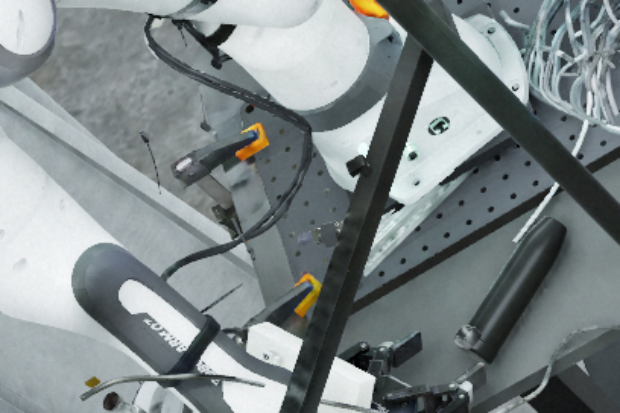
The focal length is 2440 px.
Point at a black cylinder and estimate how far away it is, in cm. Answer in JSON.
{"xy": [525, 284], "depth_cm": 227.4}
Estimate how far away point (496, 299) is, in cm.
227.1
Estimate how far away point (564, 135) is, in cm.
235.2
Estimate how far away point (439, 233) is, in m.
2.368
